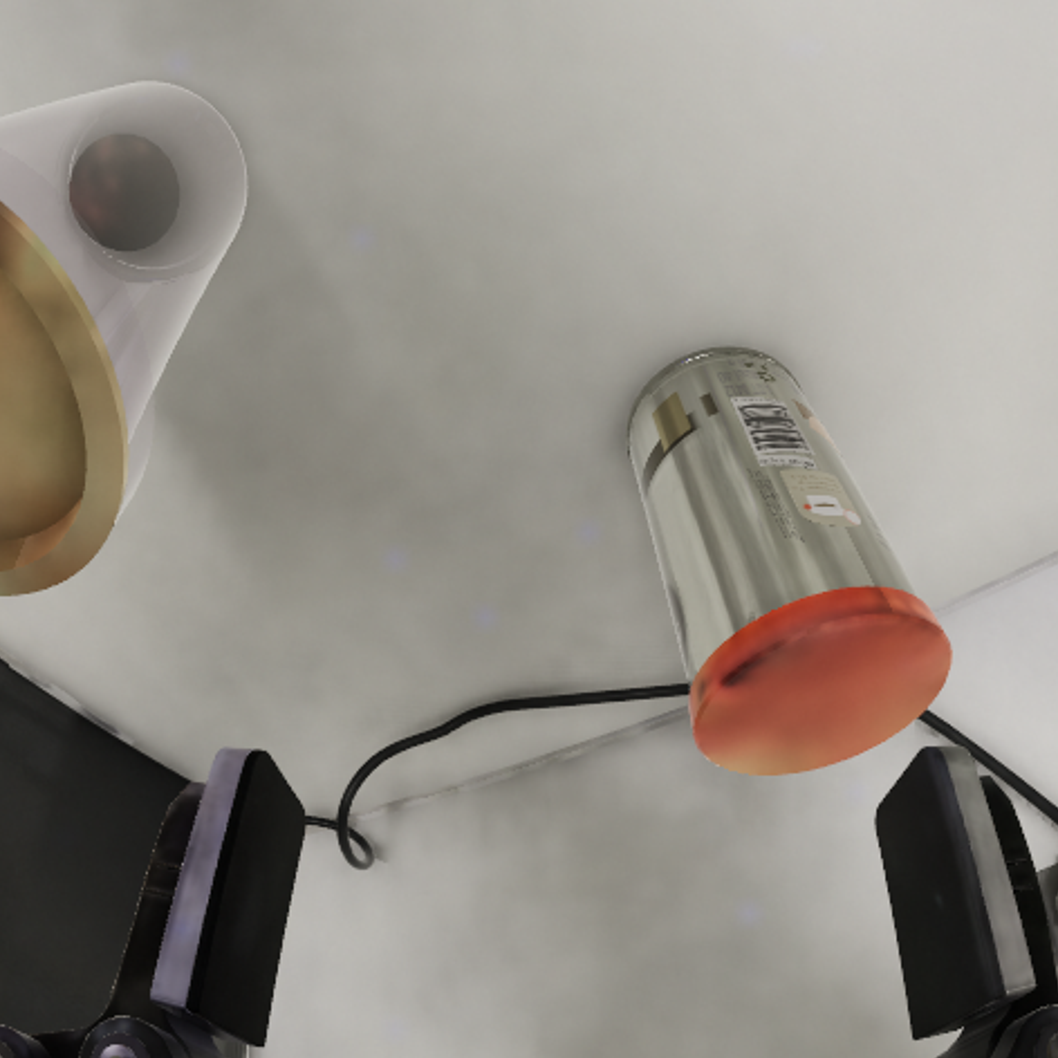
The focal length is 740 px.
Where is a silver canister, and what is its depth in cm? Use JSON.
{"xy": [704, 465], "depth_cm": 22.2}
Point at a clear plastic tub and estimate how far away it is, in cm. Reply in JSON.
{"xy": [180, 200], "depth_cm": 14.1}
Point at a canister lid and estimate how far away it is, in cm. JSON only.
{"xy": [850, 689], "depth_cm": 18.6}
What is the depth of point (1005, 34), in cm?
17.3
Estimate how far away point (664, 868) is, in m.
0.372
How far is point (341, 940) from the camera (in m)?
0.431
